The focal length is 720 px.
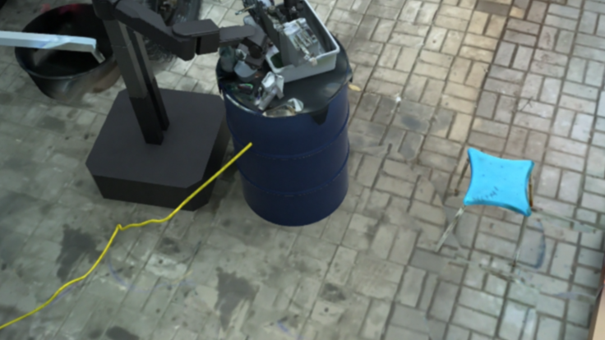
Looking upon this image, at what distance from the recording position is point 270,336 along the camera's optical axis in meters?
3.24

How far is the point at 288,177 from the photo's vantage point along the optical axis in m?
3.24

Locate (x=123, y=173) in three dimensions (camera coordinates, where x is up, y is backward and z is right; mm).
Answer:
(-18, -3520, -875)

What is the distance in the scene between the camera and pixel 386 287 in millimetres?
3356

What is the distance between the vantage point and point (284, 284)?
3.39 m

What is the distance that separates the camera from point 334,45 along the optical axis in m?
2.97

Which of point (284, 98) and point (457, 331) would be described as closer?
point (284, 98)

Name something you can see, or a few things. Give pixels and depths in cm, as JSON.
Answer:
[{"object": "camouflage rag", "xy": [289, 111], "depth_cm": 288.2}, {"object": "blue stool", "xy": [504, 178], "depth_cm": 319.4}]

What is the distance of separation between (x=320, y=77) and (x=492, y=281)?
1257 millimetres

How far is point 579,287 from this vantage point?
3293 mm

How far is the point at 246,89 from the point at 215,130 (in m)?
0.70

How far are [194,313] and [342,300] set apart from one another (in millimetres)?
686

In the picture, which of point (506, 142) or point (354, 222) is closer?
point (354, 222)

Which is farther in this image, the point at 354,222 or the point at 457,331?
the point at 354,222

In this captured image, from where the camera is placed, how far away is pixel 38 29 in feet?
14.00

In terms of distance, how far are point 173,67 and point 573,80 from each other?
7.543 ft

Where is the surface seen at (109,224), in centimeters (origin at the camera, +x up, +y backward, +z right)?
(-27.6, -362.8, -97.2)

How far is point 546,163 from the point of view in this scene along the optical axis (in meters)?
3.71
